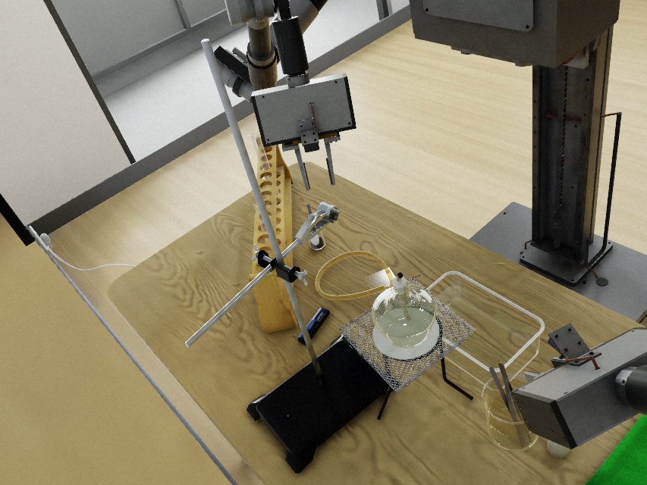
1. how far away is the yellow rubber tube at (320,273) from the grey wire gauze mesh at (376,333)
343 mm
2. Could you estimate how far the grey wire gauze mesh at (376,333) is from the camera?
867 mm
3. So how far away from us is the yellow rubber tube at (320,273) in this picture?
1191 mm
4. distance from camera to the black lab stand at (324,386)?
952 mm
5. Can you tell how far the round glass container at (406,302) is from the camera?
800 mm
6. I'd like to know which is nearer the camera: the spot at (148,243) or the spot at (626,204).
The spot at (626,204)
